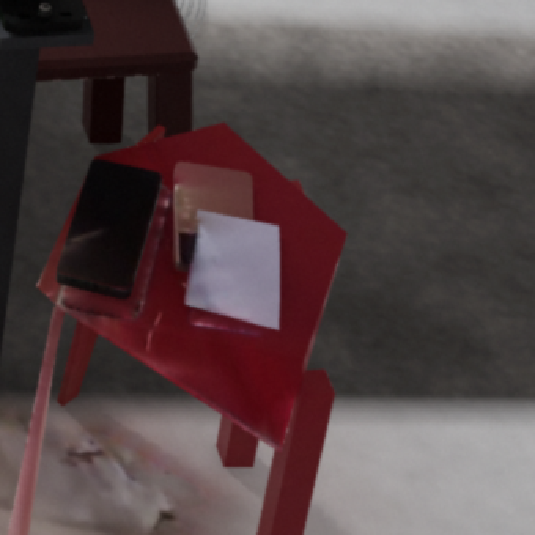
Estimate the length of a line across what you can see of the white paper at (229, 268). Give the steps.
Real span ≈ 7.5 cm
Endpoints: (190, 262), (279, 276)
Apparent span = √((279 - 190)² + (276 - 262)²) = 90 px
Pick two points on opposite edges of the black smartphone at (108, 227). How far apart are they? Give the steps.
Real span ≈ 6.5 cm
Endpoints: (72, 217), (146, 238)
Apparent span = √((146 - 72)² + (238 - 217)²) = 77 px
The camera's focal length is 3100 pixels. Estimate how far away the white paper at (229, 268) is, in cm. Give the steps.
Depth = focal length · real span / apparent span = 3100 · 7.5 / 90 = 258.3 cm
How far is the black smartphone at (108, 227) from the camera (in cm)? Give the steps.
Depth = focal length · real span / apparent span = 3100 · 6.5 / 77 = 261.7 cm
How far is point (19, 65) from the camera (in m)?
2.678
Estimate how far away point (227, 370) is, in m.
2.504
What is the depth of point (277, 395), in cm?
249.8
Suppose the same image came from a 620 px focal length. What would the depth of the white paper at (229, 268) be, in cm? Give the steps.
Depth = focal length · real span / apparent span = 620 · 7.5 / 90 = 51.7 cm
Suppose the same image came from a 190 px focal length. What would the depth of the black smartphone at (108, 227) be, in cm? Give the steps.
Depth = focal length · real span / apparent span = 190 · 6.5 / 77 = 16.0 cm
